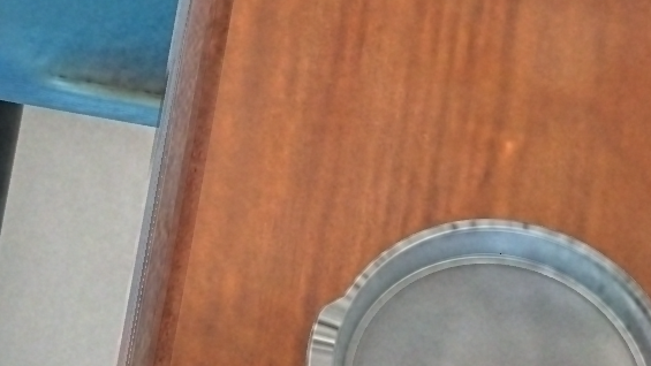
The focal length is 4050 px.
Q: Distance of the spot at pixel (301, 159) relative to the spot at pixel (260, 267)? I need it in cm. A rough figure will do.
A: 3 centimetres.
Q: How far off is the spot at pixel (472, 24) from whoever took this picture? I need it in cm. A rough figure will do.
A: 85 centimetres.
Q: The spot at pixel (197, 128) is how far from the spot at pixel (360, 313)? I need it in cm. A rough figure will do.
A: 11 centimetres.
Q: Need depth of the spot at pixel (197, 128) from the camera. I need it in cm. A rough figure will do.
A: 83 centimetres.
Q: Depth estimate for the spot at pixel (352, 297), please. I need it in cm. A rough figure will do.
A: 72 centimetres.
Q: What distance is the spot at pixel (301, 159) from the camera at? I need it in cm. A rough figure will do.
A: 83 centimetres.
